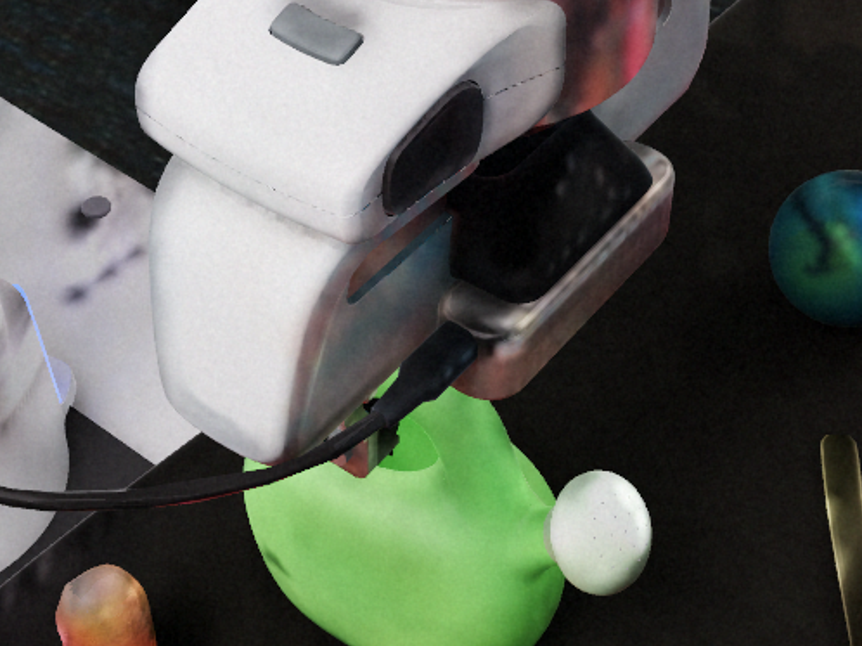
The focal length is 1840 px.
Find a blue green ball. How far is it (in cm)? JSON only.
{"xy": [850, 272], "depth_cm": 70.6}
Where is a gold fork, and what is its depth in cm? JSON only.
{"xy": [847, 555], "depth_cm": 65.4}
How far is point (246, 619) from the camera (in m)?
0.65
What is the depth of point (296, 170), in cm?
37.9
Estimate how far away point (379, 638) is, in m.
0.60
